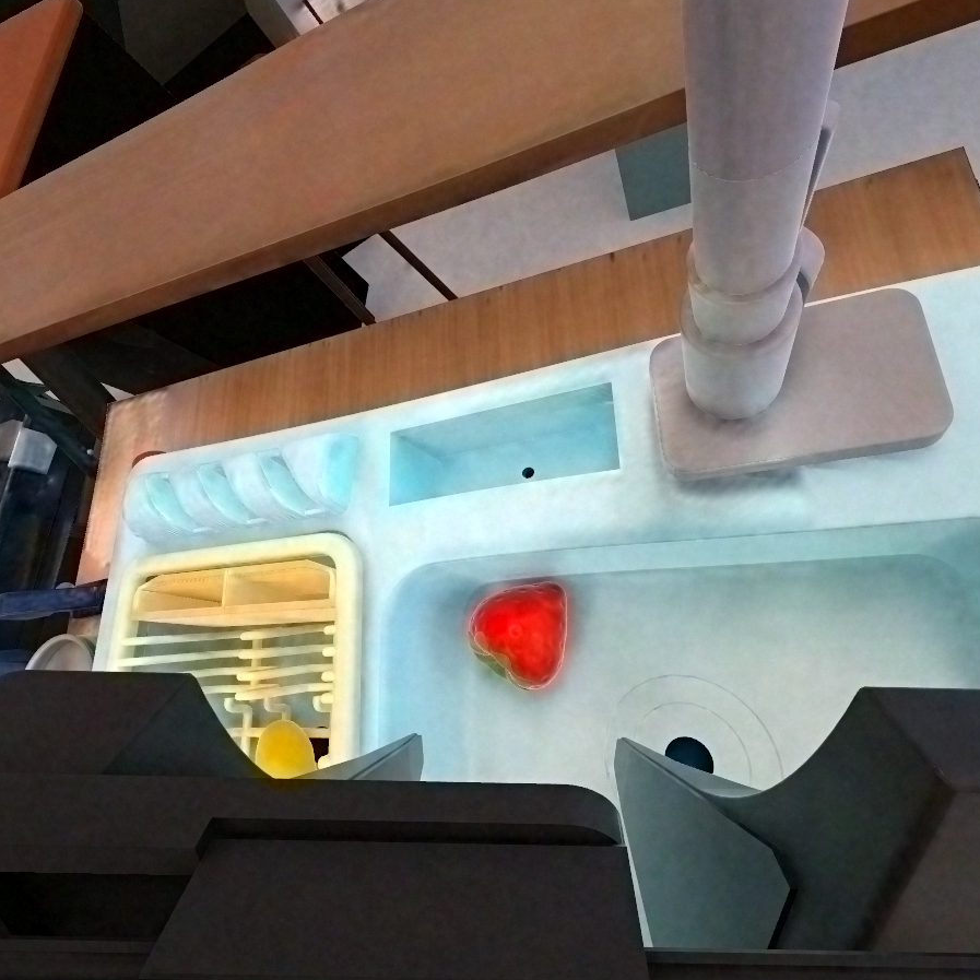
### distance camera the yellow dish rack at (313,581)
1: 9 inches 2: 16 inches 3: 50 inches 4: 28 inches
1

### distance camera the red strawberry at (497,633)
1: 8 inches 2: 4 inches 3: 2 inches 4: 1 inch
1

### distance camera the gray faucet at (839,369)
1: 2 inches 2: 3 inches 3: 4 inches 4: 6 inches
4

